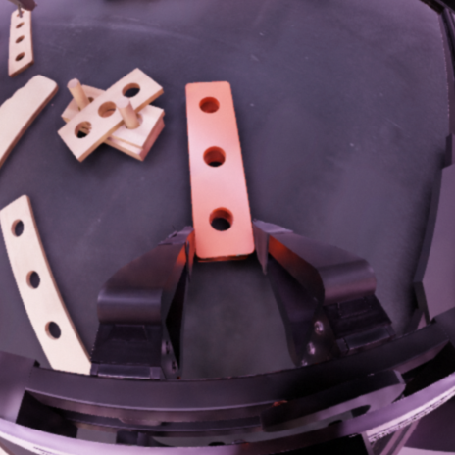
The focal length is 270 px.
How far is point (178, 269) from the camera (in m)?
0.098
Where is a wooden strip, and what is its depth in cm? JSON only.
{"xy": [148, 126], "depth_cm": 15.5}
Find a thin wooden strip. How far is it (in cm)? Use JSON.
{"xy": [99, 124], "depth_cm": 15.0}
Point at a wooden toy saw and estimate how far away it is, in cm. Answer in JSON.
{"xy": [11, 125], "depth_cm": 16.5}
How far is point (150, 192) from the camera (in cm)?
16.0
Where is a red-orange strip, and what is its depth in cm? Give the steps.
Position in the image: (218, 135)
Edge pixels: (190, 171), (243, 166)
Size in the image = sqrt((243 - 190)^2 + (171 - 166)^2) = 53 px
Actual size: about 2.9 cm
Depth = focal length * actual size / size in the image = 270 * 2.9 / 53 = 14.8 cm
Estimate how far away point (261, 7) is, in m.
0.217
